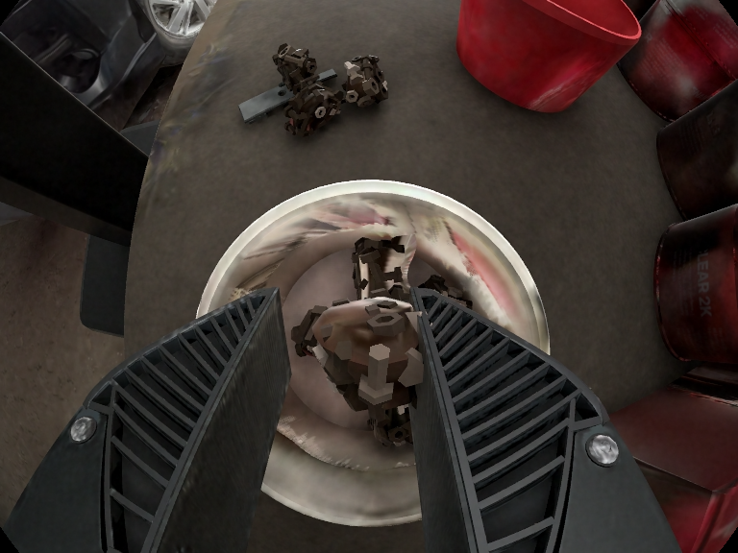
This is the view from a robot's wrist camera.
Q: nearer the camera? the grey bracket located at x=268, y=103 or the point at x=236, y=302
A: point at x=236, y=302
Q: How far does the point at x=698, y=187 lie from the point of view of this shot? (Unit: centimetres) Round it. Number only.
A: 13
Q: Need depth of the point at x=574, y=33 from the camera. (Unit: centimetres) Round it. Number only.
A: 9
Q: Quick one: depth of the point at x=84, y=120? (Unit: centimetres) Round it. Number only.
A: 26
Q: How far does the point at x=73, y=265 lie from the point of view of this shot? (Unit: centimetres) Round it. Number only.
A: 82
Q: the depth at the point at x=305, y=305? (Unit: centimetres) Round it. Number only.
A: 14
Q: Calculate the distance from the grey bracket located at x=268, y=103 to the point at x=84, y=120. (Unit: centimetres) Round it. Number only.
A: 38
